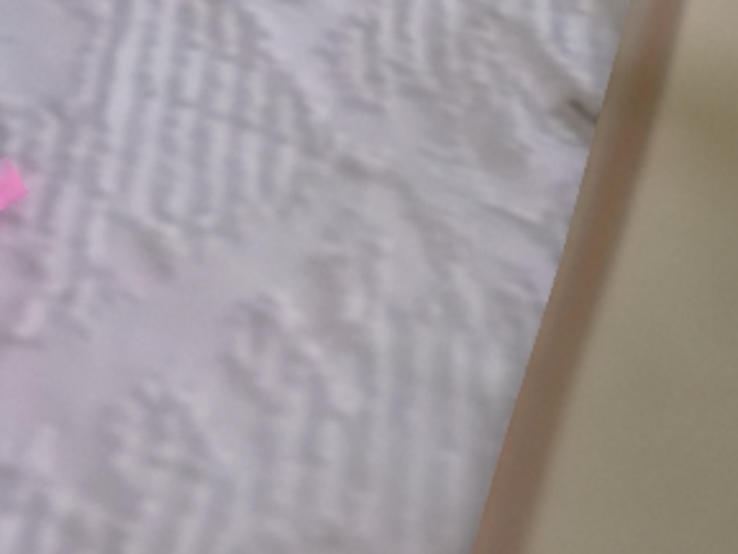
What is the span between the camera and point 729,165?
1.055ft

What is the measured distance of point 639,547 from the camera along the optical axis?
0.263 metres

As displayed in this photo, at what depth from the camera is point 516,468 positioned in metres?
0.268

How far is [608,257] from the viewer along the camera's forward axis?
11.85 inches

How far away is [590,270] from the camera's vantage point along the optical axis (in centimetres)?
29.8
